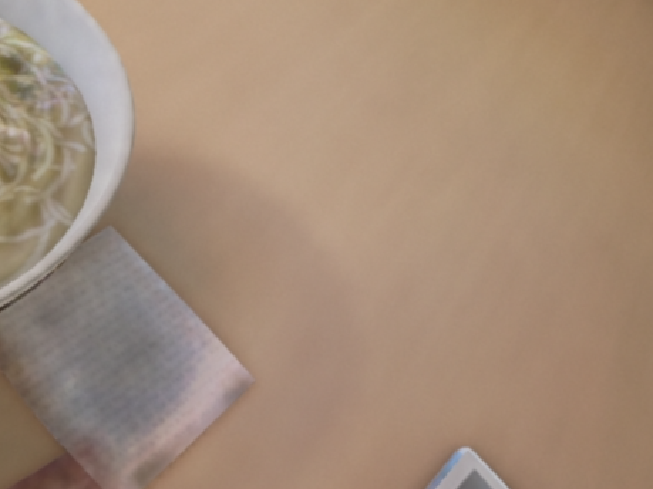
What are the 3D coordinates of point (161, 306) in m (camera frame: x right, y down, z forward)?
(-0.087, 0.033, 0.310)

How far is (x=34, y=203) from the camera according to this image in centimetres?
23.4

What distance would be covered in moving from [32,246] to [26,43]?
10.7 centimetres

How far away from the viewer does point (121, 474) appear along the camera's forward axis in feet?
0.864

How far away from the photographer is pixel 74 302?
0.974 feet

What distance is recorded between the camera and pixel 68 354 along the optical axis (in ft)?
0.928

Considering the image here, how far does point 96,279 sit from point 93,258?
13 mm

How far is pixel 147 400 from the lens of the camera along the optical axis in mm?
283

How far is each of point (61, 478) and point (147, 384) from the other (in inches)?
2.15

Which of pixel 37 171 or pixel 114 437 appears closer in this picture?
pixel 37 171

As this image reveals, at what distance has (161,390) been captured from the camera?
28.8 cm

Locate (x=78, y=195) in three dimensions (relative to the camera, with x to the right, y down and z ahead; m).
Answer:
(-0.102, -0.020, 0.244)

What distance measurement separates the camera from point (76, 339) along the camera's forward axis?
28.8cm

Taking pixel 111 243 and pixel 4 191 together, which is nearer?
pixel 4 191

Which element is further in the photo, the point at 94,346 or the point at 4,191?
the point at 94,346

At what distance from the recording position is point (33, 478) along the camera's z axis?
252 mm

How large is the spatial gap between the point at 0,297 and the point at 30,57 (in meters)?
0.136
